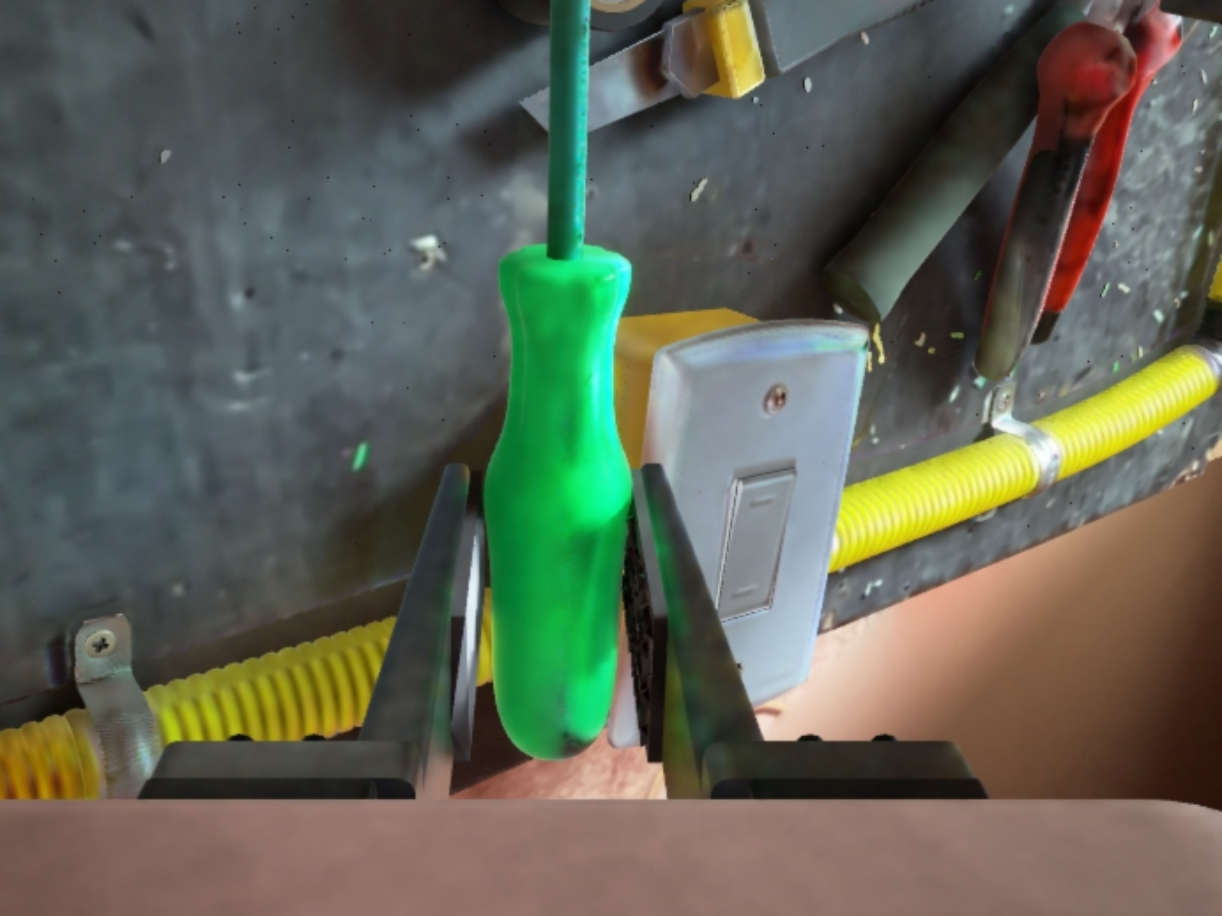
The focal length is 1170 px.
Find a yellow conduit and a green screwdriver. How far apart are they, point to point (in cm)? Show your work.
Yellow conduit: at (897, 513), depth: about 39.6 cm
Green screwdriver: at (559, 584), depth: about 19.3 cm
Offset across the image: about 11.7 cm
Depth offset = 39.6 - 19.3 = 20.3 cm
Total distance = sqrt(offset across the image^2 + depth offset^2) = sqrt(11.7^2 + 20.3^2) = 23.4 cm
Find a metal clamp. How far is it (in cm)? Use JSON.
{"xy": [998, 412], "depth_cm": 45.6}
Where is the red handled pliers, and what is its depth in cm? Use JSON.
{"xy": [1088, 83], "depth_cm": 35.4}
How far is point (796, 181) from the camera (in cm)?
35.5
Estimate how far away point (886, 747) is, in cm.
12.3
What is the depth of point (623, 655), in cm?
30.7
